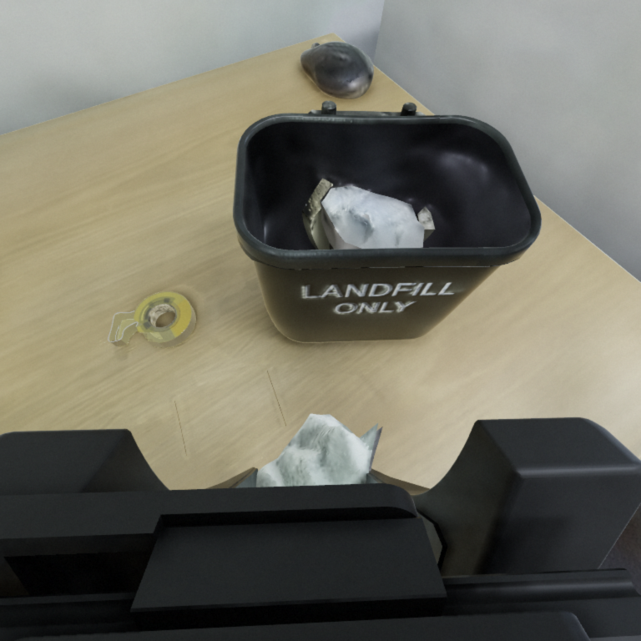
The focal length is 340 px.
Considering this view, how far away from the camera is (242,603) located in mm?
31

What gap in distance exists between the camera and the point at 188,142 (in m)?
0.458

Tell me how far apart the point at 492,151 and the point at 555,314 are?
21.6 centimetres

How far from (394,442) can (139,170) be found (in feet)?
1.454

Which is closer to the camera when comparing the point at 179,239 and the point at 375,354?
the point at 375,354

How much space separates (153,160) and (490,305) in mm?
455

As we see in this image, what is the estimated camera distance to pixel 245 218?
8.37 inches

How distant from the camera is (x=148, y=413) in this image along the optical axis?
0.999 feet

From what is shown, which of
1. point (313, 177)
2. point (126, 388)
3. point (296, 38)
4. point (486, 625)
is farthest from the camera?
point (296, 38)

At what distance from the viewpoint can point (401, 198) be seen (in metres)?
0.311

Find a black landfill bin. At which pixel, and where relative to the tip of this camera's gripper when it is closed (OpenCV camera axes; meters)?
[476,238], offset (0.133, -0.136, 0.120)

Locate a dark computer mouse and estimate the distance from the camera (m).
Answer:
[336, 72], 0.492 m

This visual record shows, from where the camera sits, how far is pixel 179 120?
476 millimetres

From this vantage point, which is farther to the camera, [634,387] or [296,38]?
[296,38]

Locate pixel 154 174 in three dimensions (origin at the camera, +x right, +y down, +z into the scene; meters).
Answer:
(-0.211, -0.186, 0.430)

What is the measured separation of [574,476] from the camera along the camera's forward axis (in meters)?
0.044

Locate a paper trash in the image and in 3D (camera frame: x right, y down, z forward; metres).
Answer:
(315, 225), at (-0.004, -0.079, 0.282)

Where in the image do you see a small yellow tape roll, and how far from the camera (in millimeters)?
(135,322), 325 millimeters

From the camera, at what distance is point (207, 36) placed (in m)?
0.580

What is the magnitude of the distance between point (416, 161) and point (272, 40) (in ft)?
1.889

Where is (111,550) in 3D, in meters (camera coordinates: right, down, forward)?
(-0.022, 0.024, 0.036)
